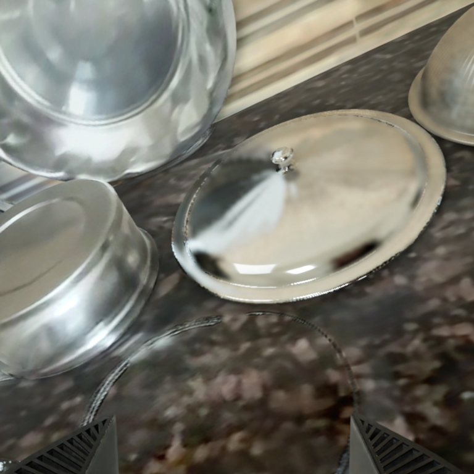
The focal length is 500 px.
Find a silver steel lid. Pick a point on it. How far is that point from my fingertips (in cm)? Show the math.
Where the fingertips would meet: pixel (233, 433), depth ≈ 17.5 cm
Silver steel lid: pixel (263, 216), depth ≈ 35.9 cm
Forward = object depth − fingertip depth = 35.9 − 17.5 = 18.4 cm
Right of the fingertips ≈ 2.0 cm
Down from the fingertips ≈ -8.4 cm
Straight-line distance = √(forward² + right² + down²) = √(18.4² + 2.0² + (-8.4)²) = 20.3 cm
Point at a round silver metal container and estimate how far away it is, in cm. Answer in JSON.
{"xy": [61, 281], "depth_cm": 32.5}
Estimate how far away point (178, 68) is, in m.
0.485
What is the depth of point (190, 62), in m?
0.480
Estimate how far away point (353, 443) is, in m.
0.158
